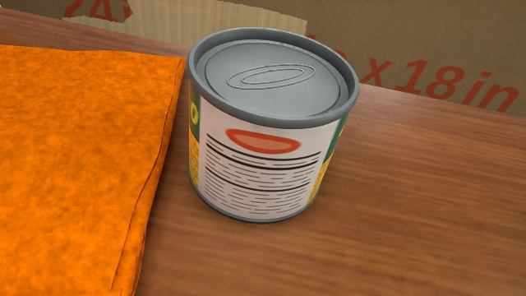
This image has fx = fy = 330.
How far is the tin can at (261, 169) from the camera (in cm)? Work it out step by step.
Actual size ≈ 5.5 cm
Edges: (189, 155), (321, 182)
Apparent size = sqrt((321 - 189)^2 + (182 - 155)^2) = 135 px
Depth = focal length * actual size / apparent size = 330 * 5.5 / 135 = 13.4 cm
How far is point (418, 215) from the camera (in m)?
0.158
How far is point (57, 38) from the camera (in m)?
0.221
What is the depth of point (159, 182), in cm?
14.9
